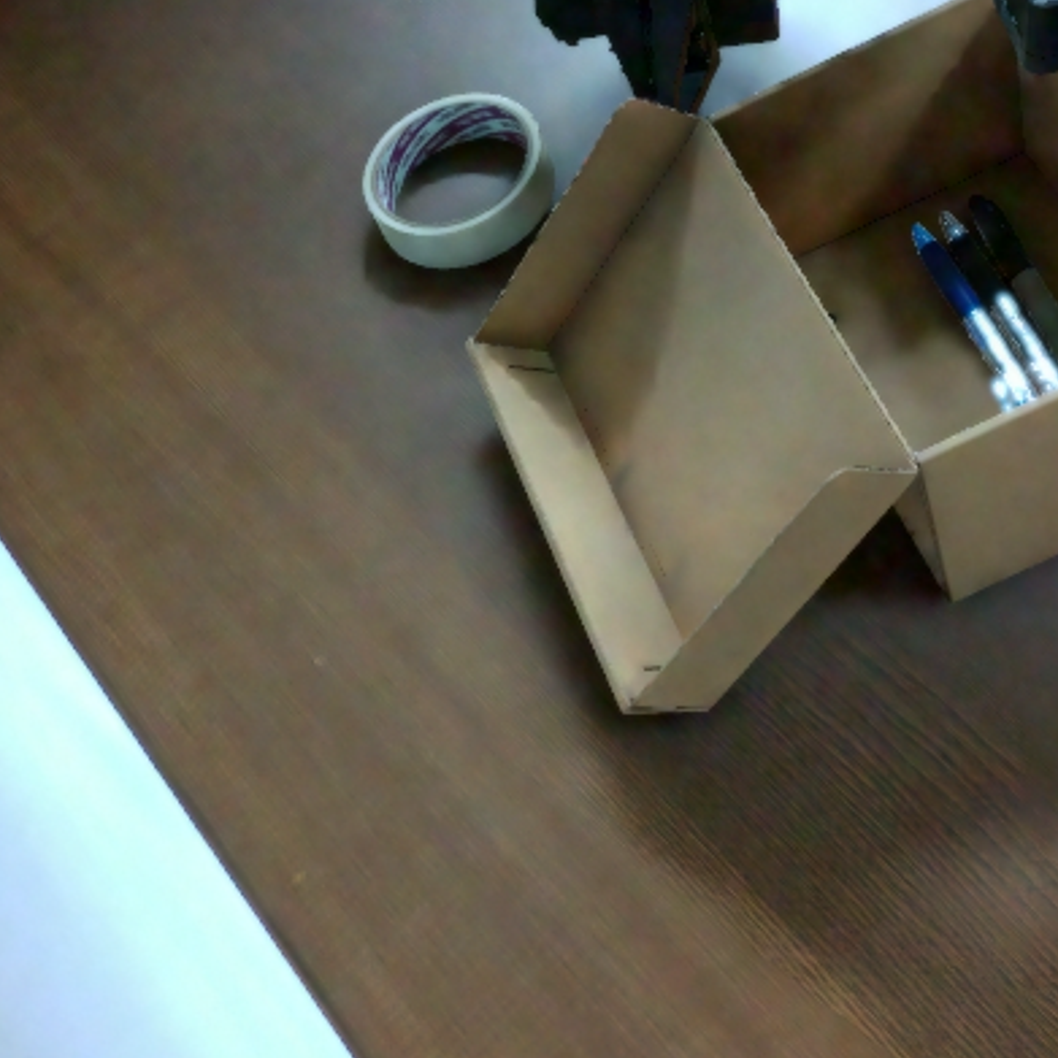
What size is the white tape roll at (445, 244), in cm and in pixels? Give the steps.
Real size ~ 8.7 cm
Opposite edges: (379, 221), (543, 139)
Apparent size = sqrt((543 - 379)**2 + (221 - 139)**2) = 183 px
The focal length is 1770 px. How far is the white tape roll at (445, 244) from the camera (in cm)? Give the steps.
Distance from the camera = focal length * real size / apparent size = 1770 * 8.7 / 183 = 84.1 cm
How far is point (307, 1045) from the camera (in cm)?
57.6
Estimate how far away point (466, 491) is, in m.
0.768
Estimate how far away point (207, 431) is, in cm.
83.0
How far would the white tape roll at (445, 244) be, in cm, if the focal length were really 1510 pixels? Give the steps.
Distance from the camera = focal length * real size / apparent size = 1510 * 8.7 / 183 = 71.8 cm
